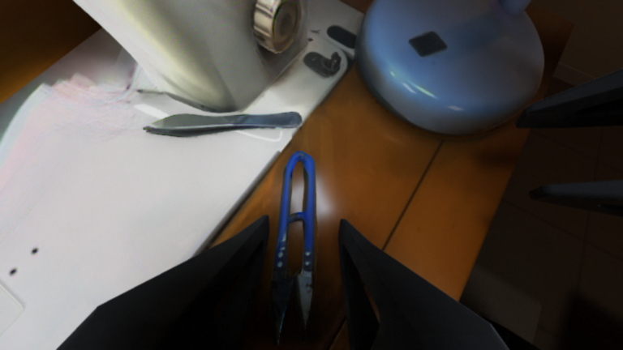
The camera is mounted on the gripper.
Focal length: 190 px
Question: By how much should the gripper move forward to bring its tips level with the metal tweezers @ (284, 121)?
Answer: 4.5 cm

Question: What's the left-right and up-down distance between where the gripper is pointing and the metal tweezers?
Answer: 1.5 cm left, 5.4 cm up

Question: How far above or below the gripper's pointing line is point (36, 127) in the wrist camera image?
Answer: 5.0 cm up

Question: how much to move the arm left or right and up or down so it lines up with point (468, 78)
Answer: 10.7 cm right, 8.1 cm up

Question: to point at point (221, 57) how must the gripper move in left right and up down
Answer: 4.4 cm left, 9.0 cm up

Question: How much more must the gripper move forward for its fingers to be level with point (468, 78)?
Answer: 5.1 cm

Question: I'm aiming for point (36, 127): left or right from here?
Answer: Left

